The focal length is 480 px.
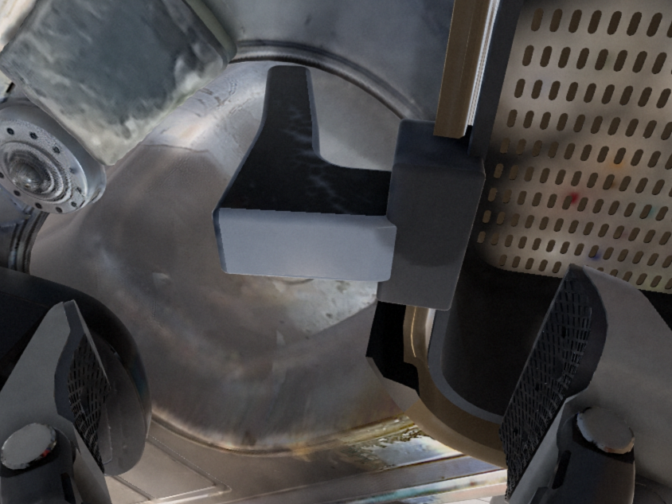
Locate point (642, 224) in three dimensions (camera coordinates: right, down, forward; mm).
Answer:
(158, -14, 255)

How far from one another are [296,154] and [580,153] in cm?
14.6

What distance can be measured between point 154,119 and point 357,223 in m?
0.174

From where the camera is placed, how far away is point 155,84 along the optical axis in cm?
25.7

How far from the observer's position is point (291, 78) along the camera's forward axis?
24.1 centimetres

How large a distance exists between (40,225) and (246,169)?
30.2 centimetres

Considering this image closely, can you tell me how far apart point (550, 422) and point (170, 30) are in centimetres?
23.7

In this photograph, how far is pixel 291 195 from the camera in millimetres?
160

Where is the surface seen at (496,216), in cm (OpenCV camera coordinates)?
(8.9, -2.0, 27.1)

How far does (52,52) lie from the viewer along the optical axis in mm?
258

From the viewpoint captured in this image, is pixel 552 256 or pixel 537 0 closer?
pixel 537 0

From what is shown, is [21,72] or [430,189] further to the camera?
[21,72]

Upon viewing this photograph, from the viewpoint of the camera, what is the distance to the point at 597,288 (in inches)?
3.51

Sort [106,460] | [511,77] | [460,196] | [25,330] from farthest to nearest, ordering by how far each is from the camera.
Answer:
[106,460], [25,330], [511,77], [460,196]

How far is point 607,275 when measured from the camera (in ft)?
0.308

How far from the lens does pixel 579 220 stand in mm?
261

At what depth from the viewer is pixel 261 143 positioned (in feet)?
0.616
